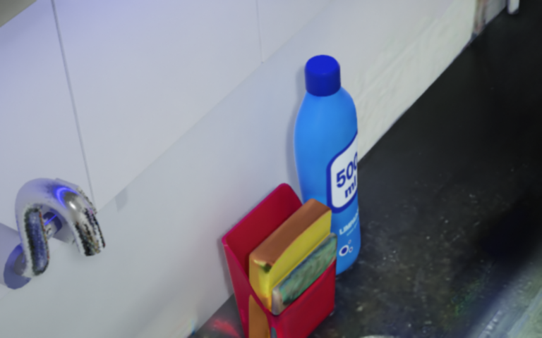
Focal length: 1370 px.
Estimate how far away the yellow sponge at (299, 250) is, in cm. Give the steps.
True size ≈ 8.3 cm
Edge pixels: (255, 292), (330, 222)
Apparent size = sqrt((330 - 255)^2 + (292 - 222)^2) = 103 px
Distance from the camera = focal length * true size / apparent size = 1370 * 8.3 / 103 = 110.4 cm
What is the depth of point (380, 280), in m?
1.163
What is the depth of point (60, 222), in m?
0.872
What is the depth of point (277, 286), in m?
1.049
